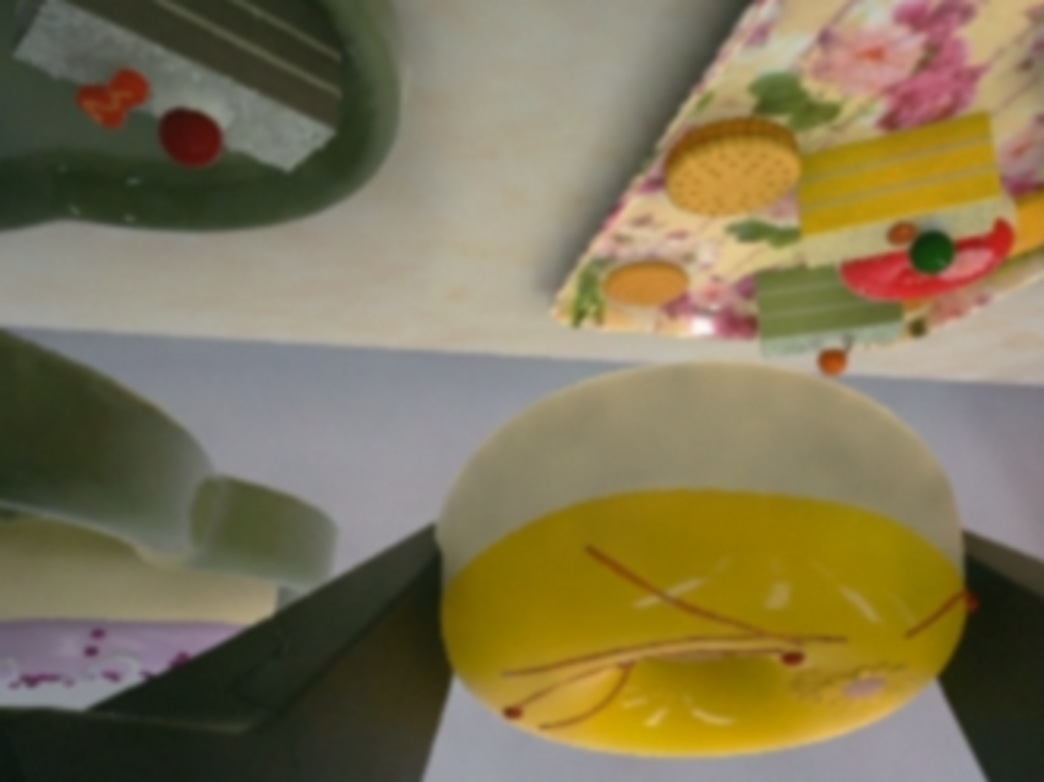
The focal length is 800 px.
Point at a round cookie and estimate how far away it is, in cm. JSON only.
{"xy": [723, 159], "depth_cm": 26.4}
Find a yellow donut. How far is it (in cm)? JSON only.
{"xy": [840, 594], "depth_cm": 7.7}
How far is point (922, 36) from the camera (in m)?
0.229
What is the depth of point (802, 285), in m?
0.374
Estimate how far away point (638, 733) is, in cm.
10.9
